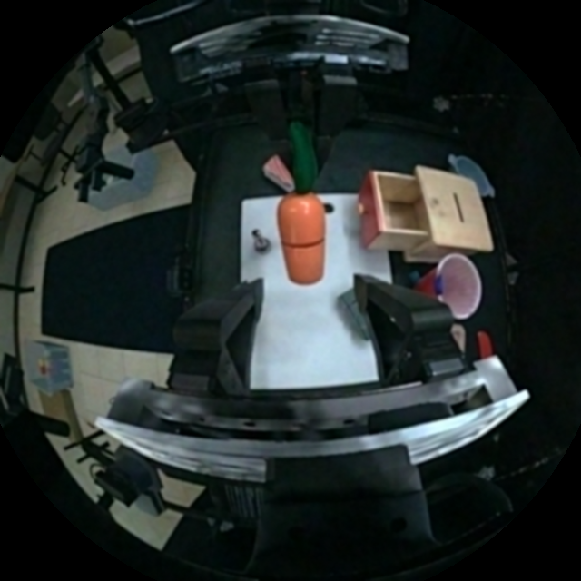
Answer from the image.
<question>Which direction, left or right, aligns the end effector with the shiny metal knob at (265, 246)?</question>
<answer>left</answer>
<question>The orange carrot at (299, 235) or the light wooden box at (438, 221): which one is nearer the fingertips?</question>
<answer>the orange carrot</answer>
<question>nearest to the jaws — the spot at (240, 246) or the spot at (295, 228)?</question>
<answer>the spot at (295, 228)</answer>
<question>What's the straight-line gap from fingertip to the spot at (281, 363)? (in meters)</question>
<answer>approximately 0.258 metres</answer>
<question>Give me the range from the camera to the shiny metal knob at (265, 246). (in meters)</question>
<answer>approximately 0.372 metres</answer>
